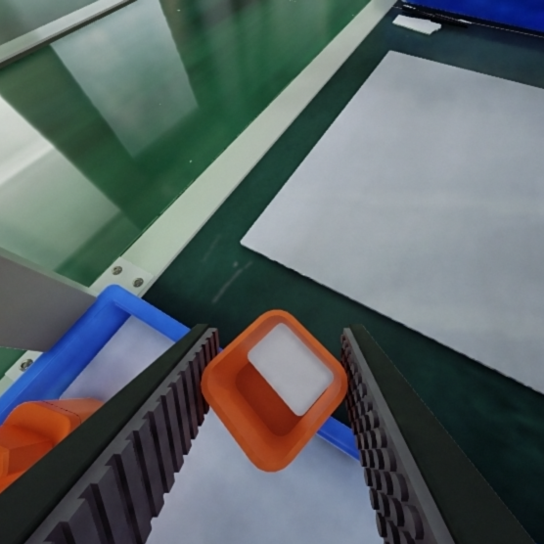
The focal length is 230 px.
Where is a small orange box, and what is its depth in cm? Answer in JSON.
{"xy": [270, 396], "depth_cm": 8.8}
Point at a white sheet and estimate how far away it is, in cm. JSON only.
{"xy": [475, 237], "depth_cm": 20.6}
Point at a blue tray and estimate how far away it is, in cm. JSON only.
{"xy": [104, 323], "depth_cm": 15.6}
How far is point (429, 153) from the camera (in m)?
0.252
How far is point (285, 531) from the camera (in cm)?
12.0
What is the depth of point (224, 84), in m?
0.320
